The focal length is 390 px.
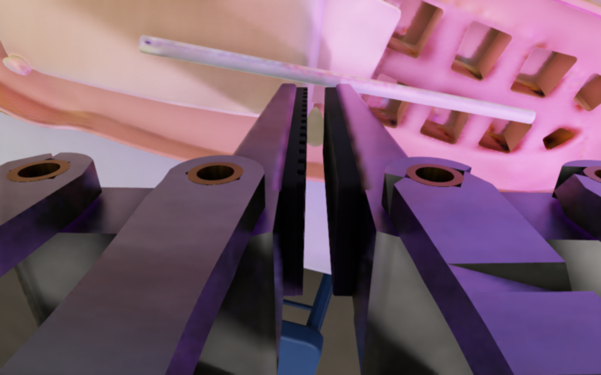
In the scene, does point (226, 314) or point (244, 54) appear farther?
point (244, 54)

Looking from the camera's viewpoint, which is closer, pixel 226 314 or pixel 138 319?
pixel 138 319

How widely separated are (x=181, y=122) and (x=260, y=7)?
2.46 inches

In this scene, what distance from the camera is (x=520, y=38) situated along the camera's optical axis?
10.7 cm

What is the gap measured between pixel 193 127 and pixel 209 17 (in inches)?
1.93

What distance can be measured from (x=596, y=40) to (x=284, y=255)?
10.6 cm

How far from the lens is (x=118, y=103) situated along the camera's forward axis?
0.158 meters

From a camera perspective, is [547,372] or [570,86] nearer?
[547,372]

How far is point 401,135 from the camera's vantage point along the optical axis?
0.436ft

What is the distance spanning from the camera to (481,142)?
131 millimetres

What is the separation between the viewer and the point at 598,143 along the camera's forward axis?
0.121 m

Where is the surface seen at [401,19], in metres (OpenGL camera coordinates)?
(0.032, 0.052, -0.121)

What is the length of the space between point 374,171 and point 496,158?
3.76 inches

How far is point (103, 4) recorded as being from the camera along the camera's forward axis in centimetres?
12.4

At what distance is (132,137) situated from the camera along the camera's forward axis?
0.159m

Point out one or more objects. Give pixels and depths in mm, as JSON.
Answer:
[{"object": "thin stick", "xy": [500, 109], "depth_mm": 116}]

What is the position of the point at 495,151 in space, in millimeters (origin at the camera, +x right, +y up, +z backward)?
(65, 12, -130)

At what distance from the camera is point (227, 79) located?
129 mm
